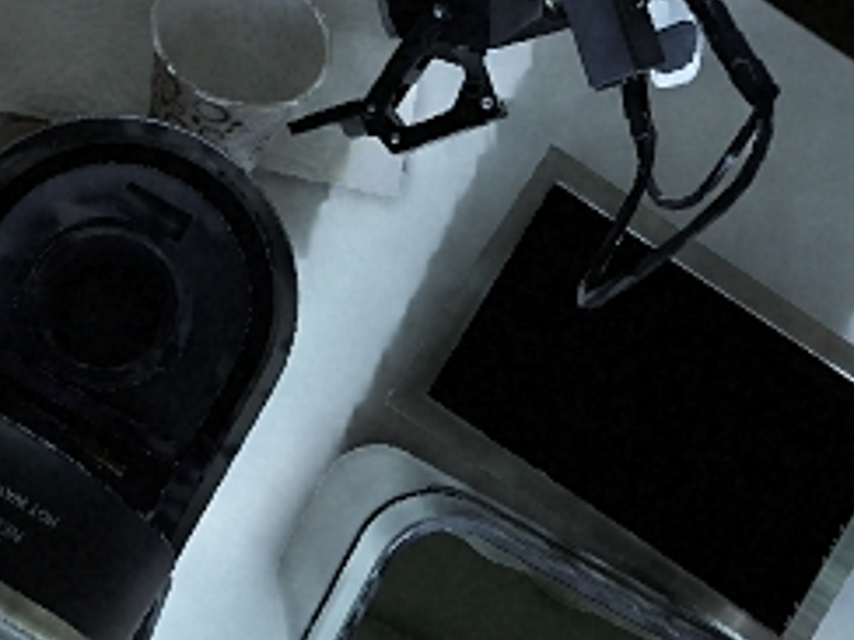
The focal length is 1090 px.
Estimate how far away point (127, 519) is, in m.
0.249
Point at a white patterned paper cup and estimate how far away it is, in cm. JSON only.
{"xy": [250, 82], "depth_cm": 60.1}
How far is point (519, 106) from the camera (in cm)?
66.0
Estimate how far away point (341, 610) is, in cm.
42.4
